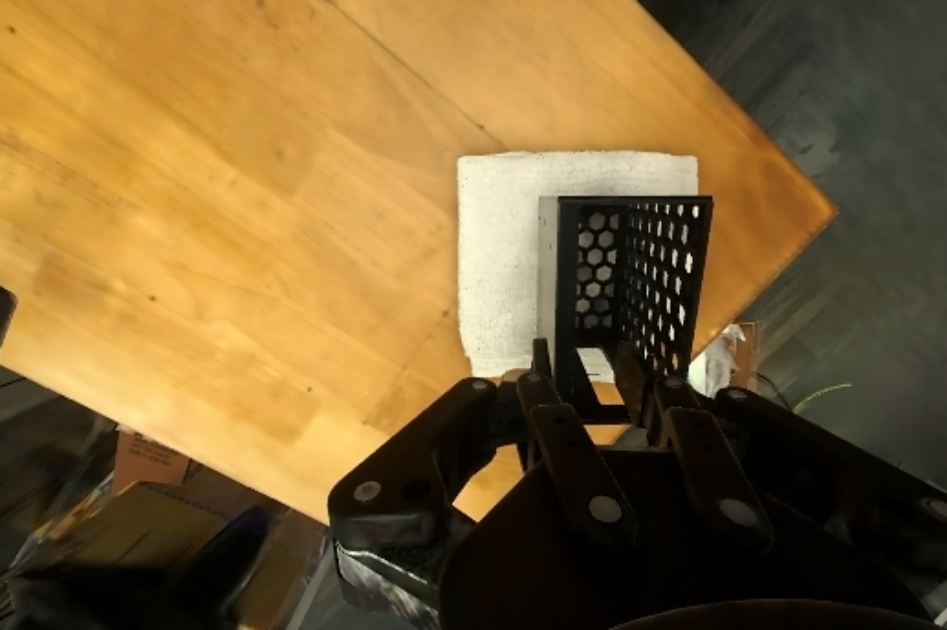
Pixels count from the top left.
Operator: In the image, to point at the surface at (682, 129), up or down for the end effector? Answer in a sentence.
Robot: Seen from the hand camera, aiming at the surface at (682, 129) calls for a shift up.
Operator: Left of the end effector or right of it, where's the surface at (226, 308)? Answer in a sentence.
Robot: To line up with the surface at (226, 308), the gripper must shift left.
Operator: How far must you still advance to be level with the black open-top container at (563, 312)? Answer in a sentence.
Robot: The gripper's remaining advance to be level with the black open-top container is 2.7 centimetres.
Operator: For the hand to aim right at the black open-top container, up or down according to its camera? Answer in a sentence.
Robot: The gripper, to aim squarely at the black open-top container, must move in the image up.
Operator: Q: in the end effector's frame, how should the end effector translate to align with the surface at (671, 215)? Answer in a sentence.
Robot: The lateral and vertical move bringing the gripper in line with the surface at (671, 215) is 6.2 centimetres to the right and 6.3 centimetres up.
Operator: What lateral correction lines the TCP up with the black open-top container? Answer in a sentence.
Robot: Compared with the fingertips, the black open-top container sits off to the side by 0.6 centimetres to the left.
